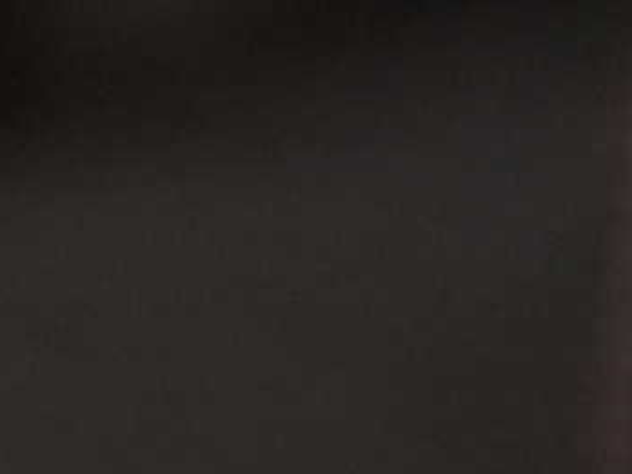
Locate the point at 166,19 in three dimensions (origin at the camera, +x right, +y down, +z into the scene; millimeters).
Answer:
(-13, -19, 117)

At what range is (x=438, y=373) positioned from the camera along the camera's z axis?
0.404 feet

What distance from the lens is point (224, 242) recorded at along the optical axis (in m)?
0.12

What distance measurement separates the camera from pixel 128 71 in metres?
0.12

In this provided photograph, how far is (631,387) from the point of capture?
12.4 centimetres

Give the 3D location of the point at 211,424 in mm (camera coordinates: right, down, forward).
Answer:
(-9, 17, 122)

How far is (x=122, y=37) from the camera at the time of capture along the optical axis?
117 mm

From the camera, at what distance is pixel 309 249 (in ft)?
0.40

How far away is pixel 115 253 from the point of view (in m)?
0.12

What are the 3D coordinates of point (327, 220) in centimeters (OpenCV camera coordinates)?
(0.1, -0.1, 12.0)

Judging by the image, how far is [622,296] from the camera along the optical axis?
123 millimetres

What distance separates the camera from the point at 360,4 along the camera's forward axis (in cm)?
11.8
